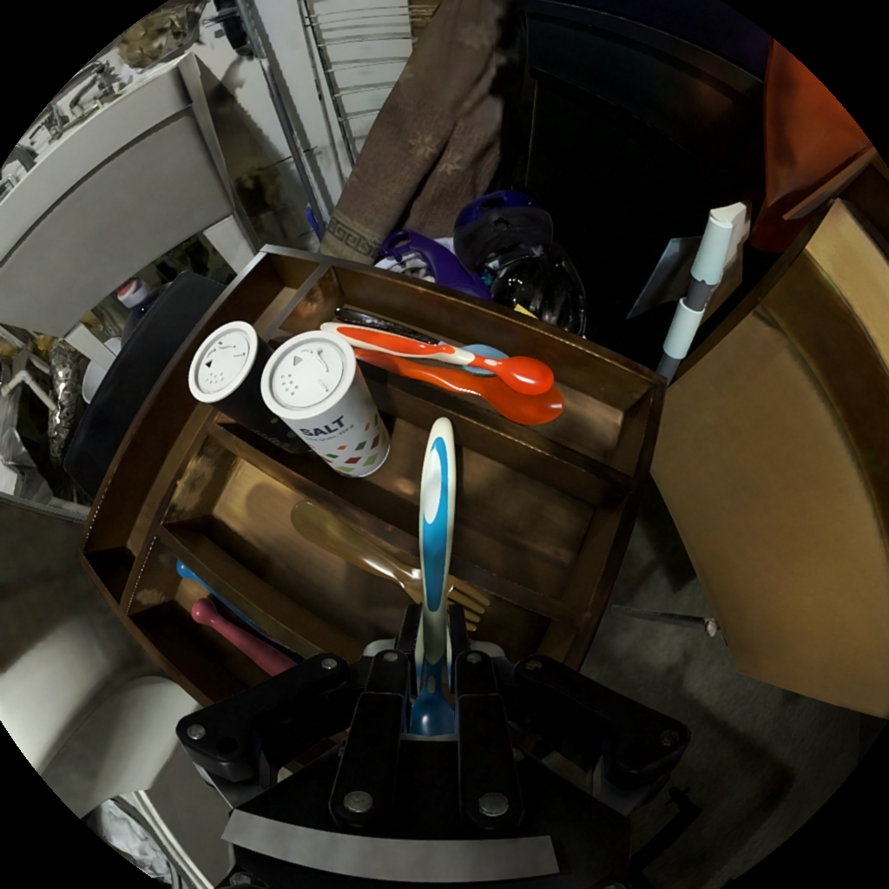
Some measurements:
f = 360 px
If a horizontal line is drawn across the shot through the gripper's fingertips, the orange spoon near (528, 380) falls above it.
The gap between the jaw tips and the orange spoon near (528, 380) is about 0.143 m.
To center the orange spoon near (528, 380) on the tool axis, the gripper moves 0.053 m right and 0.111 m up.
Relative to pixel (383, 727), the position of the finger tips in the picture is higher.
